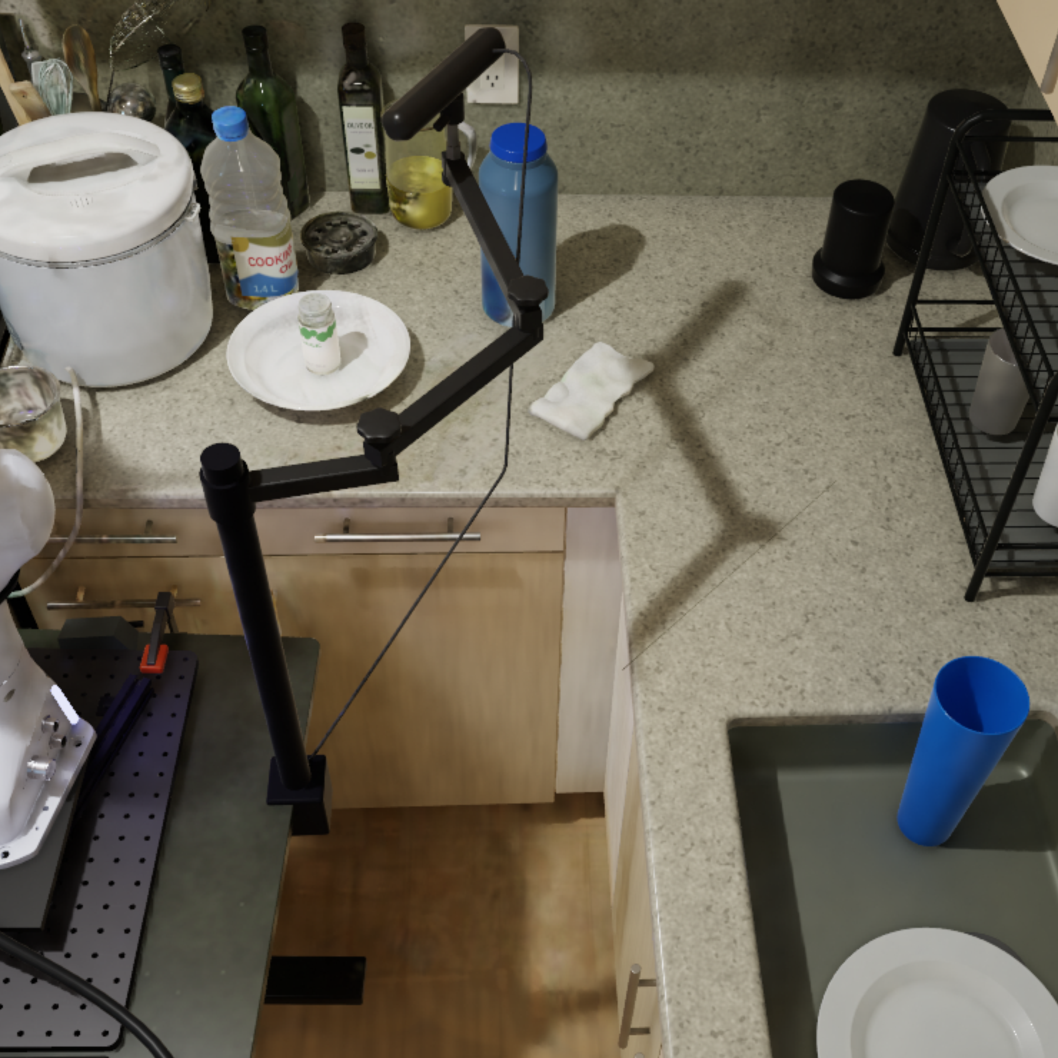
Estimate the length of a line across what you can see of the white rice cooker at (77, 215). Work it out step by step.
Physical size: about 33.2 cm
Edge pixels: (63, 114), (101, 387)
Size in pixels = sqrt((101 - 63)^2 + (387 - 114)^2) = 276 px
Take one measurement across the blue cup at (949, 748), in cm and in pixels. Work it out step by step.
Physical size: about 8.0 cm
Edge pixels: (919, 733), (992, 770)
Size in pixels = sqrt((992 - 919)^2 + (770 - 733)^2) = 82 px
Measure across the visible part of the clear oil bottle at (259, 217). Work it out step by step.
Physical size: about 10.2 cm
Edge pixels: (210, 227), (289, 212)
Size in pixels = sqrt((289 - 210)^2 + (227 - 212)^2) = 80 px
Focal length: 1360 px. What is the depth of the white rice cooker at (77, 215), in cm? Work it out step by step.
Distance from the camera = focal length * physical size / size in pixels = 1360 * 33.2 / 276 = 163.6 cm
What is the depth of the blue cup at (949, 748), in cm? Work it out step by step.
Distance from the camera = focal length * physical size / size in pixels = 1360 * 8.0 / 82 = 132.7 cm
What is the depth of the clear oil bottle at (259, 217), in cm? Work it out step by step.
Distance from the camera = focal length * physical size / size in pixels = 1360 * 10.2 / 80 = 173.4 cm
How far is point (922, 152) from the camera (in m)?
1.89
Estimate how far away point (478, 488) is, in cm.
164.4
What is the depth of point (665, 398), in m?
1.77
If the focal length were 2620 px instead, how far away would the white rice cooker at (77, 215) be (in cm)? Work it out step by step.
Distance from the camera = focal length * physical size / size in pixels = 2620 * 33.2 / 276 = 315.2 cm
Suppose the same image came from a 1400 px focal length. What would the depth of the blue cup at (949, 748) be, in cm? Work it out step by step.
Distance from the camera = focal length * physical size / size in pixels = 1400 * 8.0 / 82 = 136.6 cm
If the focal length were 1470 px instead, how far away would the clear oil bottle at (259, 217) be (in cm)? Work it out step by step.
Distance from the camera = focal length * physical size / size in pixels = 1470 * 10.2 / 80 = 187.4 cm
